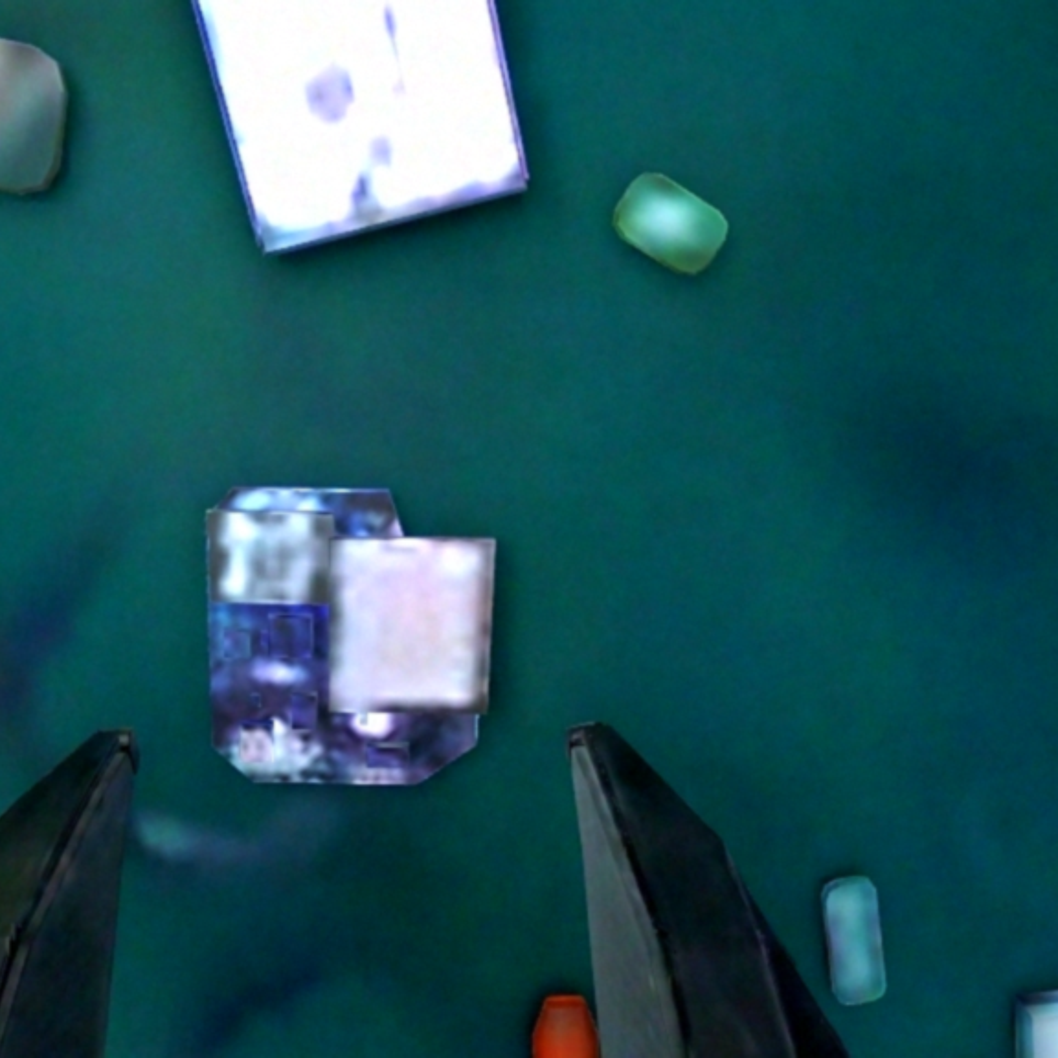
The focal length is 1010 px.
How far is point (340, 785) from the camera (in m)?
0.12
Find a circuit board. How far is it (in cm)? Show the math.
Position in the image: (296, 607)
Opposite edges: (209, 633), (490, 638)
Apparent span = √((490 − 209)² + (638 − 633)²) = 281 px
True span ≈ 3.1 cm
Distance from the camera = focal length × true span ÷ apparent span = 1010 × 3.1 ÷ 281 = 11.1 cm
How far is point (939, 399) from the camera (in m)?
0.11
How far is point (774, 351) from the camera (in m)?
0.10
